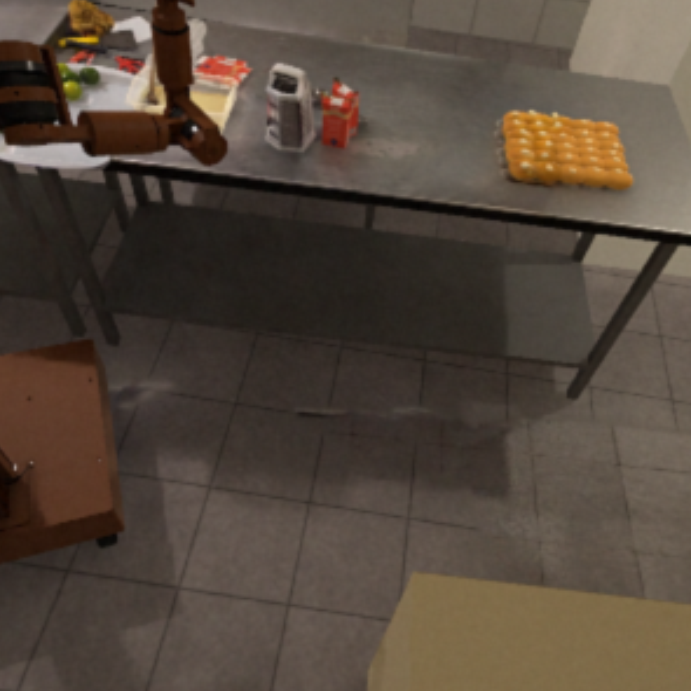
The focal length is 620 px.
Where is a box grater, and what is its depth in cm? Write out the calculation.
Location: (291, 104)
Endpoints: (289, 151), (293, 68)
Size in pixels = sqrt((293 - 289)^2 + (151 - 68)^2) = 83 px
True size: about 20.7 cm
Depth = focal length * true size / size in pixels = 620 * 20.7 / 83 = 154.6 cm
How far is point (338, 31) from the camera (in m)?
2.088
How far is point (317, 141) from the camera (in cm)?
172.2
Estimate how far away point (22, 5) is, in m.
1.892
